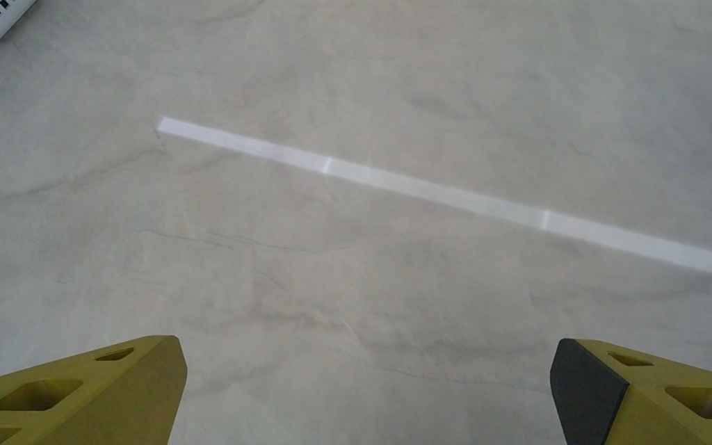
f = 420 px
lens-to-surface at <564, 86> distance - 10.1 inches
the surface at <392, 179> depth (from camera) - 10.0 inches
the surface at <293, 140> distance from lens - 10.9 inches
the surface at <53, 394> z distance from camera - 2.9 inches
sensor-to-surface at <80, 147> distance - 12.1 inches
the surface at <167, 382> depth from viewpoint - 3.5 inches
the surface at <284, 252> distance to camera - 9.7 inches
3D distance between the surface at <167, 382> and the surface at <392, 179> - 7.3 inches
